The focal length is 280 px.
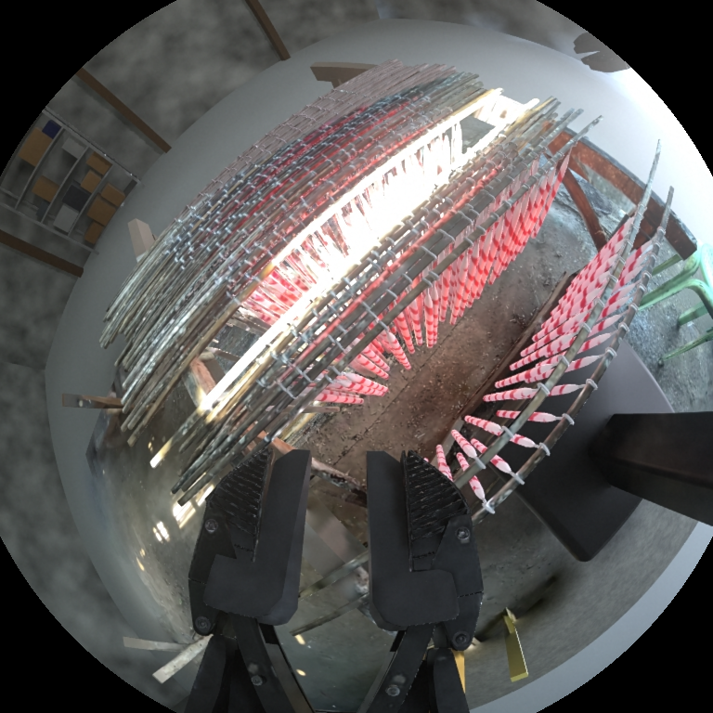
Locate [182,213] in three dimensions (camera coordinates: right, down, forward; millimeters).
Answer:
(-385, -318, 466)

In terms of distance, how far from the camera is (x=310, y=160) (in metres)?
0.38

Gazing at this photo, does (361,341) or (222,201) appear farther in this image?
(222,201)

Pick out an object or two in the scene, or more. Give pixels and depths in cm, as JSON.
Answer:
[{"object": "grey rod", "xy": [523, 224], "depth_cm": 40.7}, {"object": "drying rack", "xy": [590, 160], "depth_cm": 28.0}]

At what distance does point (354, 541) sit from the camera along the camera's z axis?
0.31m

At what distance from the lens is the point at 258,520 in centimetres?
8.6

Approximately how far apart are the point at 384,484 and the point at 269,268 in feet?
1.06

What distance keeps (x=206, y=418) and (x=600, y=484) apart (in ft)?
3.07

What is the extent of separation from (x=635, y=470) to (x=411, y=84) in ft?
3.12

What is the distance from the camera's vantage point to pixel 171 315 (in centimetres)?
38.3

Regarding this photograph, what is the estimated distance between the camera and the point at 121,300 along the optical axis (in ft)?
1.46

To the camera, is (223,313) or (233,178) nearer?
(223,313)

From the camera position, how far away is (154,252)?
17.80 inches

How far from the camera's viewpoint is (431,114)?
13.56 inches

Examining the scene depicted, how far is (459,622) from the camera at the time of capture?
52 mm

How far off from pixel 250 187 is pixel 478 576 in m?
0.56

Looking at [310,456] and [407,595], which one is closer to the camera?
[407,595]

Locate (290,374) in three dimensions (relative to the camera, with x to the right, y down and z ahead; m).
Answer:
(-0.076, 0.021, 0.309)
